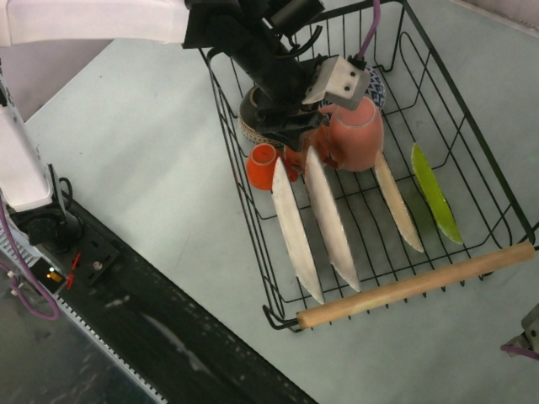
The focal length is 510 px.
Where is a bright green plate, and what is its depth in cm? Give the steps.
Pixel: (439, 212)
Edge pixels: (412, 148), (455, 242)
Span in pixels = sqrt((455 - 412)^2 + (242 - 148)^2) = 103 px
Real span ≈ 13.4 cm
Depth = focal length * real span / span in pixels = 510 * 13.4 / 103 = 66.3 cm
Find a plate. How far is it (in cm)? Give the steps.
Pixel: (288, 228)
Edge pixels: (275, 167), (314, 297)
Span in pixels = sqrt((314 - 275)^2 + (297 - 167)^2) = 136 px
Real span ≈ 16.9 cm
Depth = focal length * real span / span in pixels = 510 * 16.9 / 136 = 63.4 cm
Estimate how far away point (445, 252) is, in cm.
73.2
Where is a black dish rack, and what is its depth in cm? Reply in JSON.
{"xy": [461, 273], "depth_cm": 51.5}
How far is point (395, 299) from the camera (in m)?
0.518
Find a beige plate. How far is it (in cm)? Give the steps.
Pixel: (392, 193)
Edge pixels: (375, 155), (414, 248)
Span in pixels = sqrt((414 - 375)^2 + (248 - 155)^2) = 101 px
Real span ≈ 13.2 cm
Depth = focal length * real span / span in pixels = 510 * 13.2 / 101 = 66.7 cm
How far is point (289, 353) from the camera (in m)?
0.702
